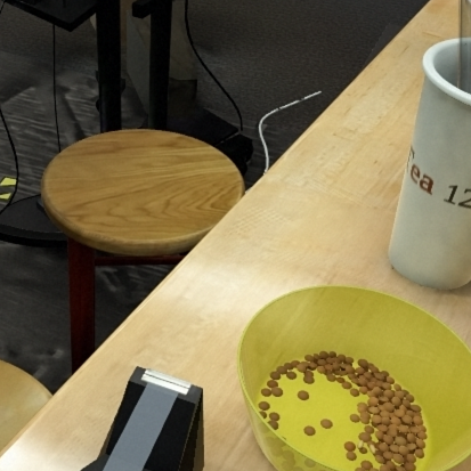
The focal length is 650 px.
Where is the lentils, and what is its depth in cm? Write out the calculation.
Location: (406, 441)
Edge pixels: (371, 422), (422, 449)
Apparent size = sqrt((422 - 371)^2 + (449 - 422)^2) = 58 px
Real size: about 2.8 cm
Depth = focal length * real size / apparent size = 650 * 2.8 / 58 = 31.4 cm
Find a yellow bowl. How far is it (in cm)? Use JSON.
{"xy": [454, 389], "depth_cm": 33.2}
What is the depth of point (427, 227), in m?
0.394
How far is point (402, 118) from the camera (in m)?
0.585
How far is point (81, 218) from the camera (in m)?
0.970
